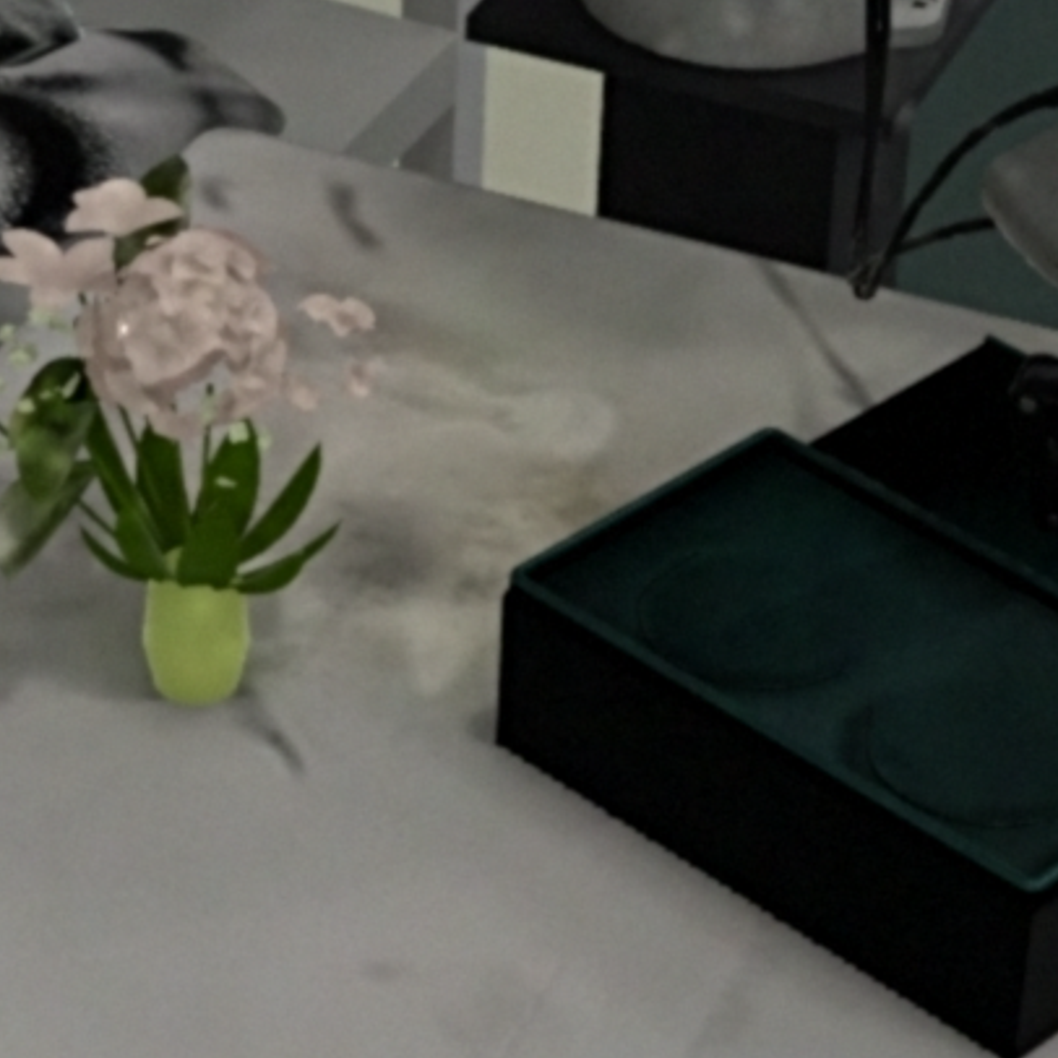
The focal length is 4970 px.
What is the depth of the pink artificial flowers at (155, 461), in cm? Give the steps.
Physical span ≈ 18.8 cm
Endpoints: (111, 180), (193, 703)
Span in the image = √((193 − 111)² + (703 − 180)²) = 529 px
Depth = focal length × physical span ÷ span in the image = 4970 × 18.8 ÷ 529 = 176.6 cm
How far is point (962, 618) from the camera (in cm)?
173.8
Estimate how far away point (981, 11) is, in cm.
222.1
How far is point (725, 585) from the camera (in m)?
1.747
